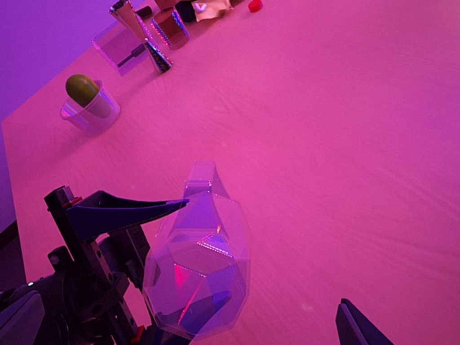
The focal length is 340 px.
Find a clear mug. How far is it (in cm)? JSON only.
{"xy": [196, 265], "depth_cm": 20.1}
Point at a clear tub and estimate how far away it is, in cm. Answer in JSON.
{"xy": [100, 113], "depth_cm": 71.0}
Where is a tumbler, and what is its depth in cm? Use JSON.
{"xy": [167, 21], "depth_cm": 76.0}
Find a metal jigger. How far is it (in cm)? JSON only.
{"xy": [160, 63], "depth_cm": 76.0}
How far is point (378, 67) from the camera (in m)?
0.479
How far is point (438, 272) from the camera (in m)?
0.299
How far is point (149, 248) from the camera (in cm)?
34.6
